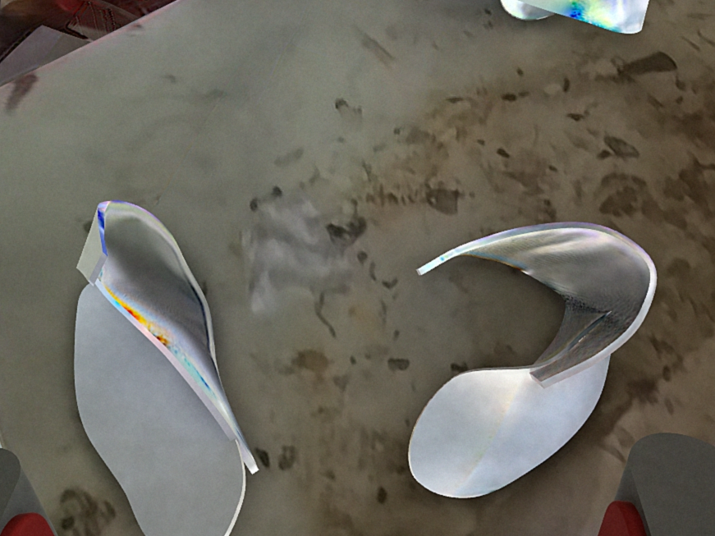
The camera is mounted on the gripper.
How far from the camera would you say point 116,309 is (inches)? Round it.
Close to 10in.

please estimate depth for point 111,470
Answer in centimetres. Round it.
Depth: 22cm.

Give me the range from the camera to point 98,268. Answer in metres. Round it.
Looks like 0.20m.

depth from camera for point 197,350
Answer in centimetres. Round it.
Close to 24cm.

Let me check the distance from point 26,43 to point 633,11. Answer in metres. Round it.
Just about 1.47m.

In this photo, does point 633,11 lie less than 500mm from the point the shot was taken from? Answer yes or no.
yes

